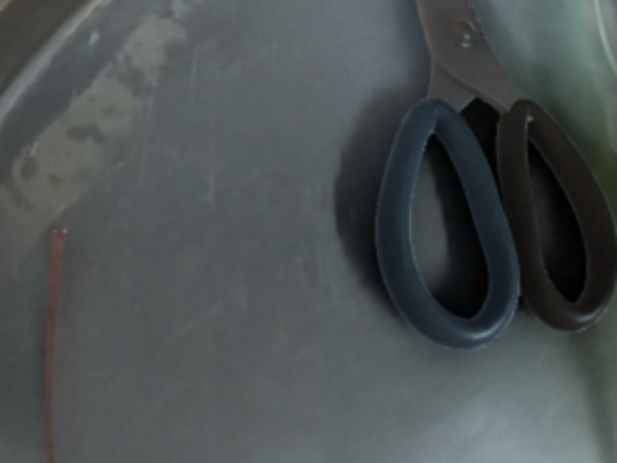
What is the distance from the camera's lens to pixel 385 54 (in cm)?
20.1

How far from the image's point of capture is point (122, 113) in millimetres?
181

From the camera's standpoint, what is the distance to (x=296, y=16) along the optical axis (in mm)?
201

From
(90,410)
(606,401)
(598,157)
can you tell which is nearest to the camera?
(90,410)

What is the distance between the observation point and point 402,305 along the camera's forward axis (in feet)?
0.534

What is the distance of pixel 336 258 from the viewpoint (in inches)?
6.91

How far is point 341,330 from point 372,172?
52 mm

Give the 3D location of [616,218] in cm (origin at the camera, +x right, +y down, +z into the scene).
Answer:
(11.5, -0.3, 19.4)

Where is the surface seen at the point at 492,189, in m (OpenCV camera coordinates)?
(0.058, -0.012, 0.174)

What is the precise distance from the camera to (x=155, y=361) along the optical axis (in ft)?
0.522

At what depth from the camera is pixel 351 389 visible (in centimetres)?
16.4

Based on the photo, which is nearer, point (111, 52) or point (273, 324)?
point (273, 324)

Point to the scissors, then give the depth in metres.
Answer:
(507, 244), 0.169 metres

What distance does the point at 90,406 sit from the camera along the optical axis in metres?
0.152

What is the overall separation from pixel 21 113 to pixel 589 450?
0.222 meters

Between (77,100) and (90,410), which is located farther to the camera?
(77,100)

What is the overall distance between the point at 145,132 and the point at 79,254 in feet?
0.149

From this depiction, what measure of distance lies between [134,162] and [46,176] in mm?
29
